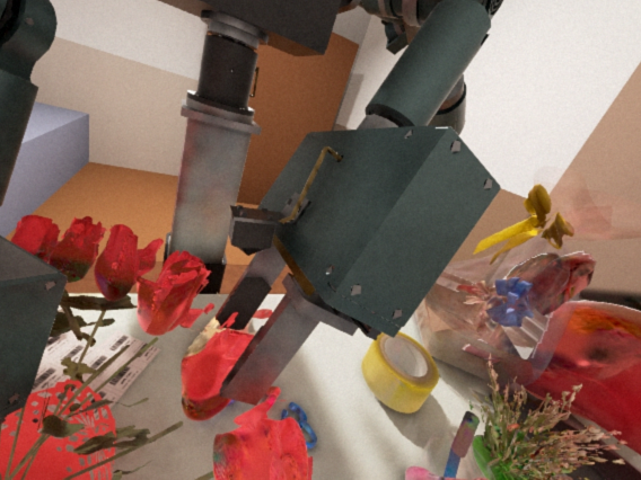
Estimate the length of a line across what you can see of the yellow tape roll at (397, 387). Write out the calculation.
Actual span ≈ 12.7 cm
Opposite edges: (378, 398), (418, 343)
Span in pixels = √((418 − 378)² + (398 − 343)²) = 68 px
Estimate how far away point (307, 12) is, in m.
0.46
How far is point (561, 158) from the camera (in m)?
1.41
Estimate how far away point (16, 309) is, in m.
0.14
